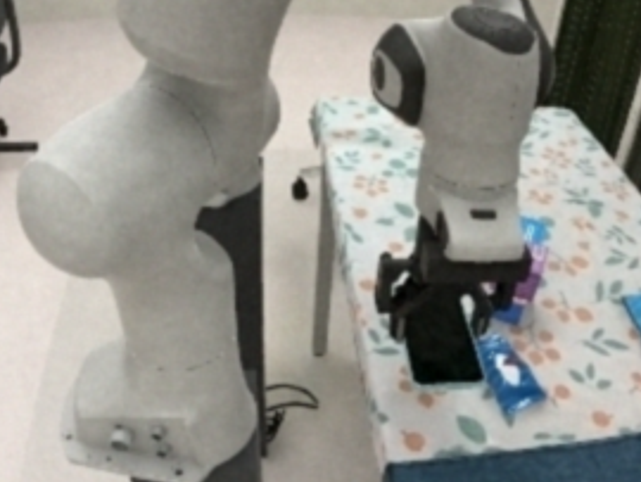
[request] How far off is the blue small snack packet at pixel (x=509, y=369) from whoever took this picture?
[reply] 0.726 meters
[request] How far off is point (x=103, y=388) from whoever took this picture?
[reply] 0.607 meters
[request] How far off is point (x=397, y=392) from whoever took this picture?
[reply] 0.733 meters
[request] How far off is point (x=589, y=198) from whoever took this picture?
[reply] 1.104 meters
